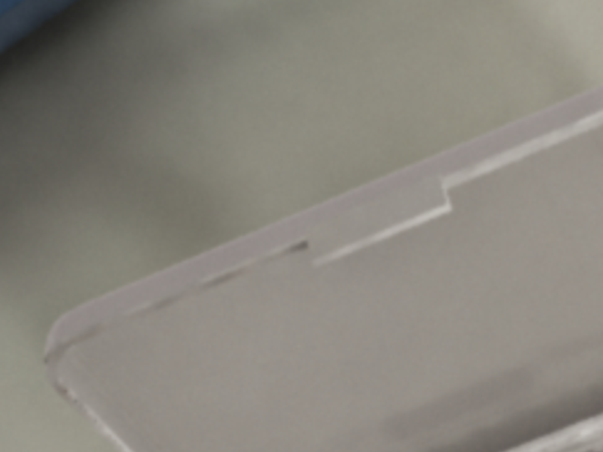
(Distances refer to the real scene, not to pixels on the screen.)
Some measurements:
The straight-line distance between the spot at <274, 249> and the spot at <55, 155> is 8.4 cm.
The straight-line distance between the spot at <259, 259> and the spot at <229, 28> is 7.5 cm.
The straight-line distance between the spot at <435, 212> and the spot at <249, 212> is 8.0 cm.
From where the picture was taken, the spot at <249, 212> is about 27.0 cm away.
Comparing the spot at <435, 212> and the spot at <55, 155>, the more distant object is the spot at <55, 155>.
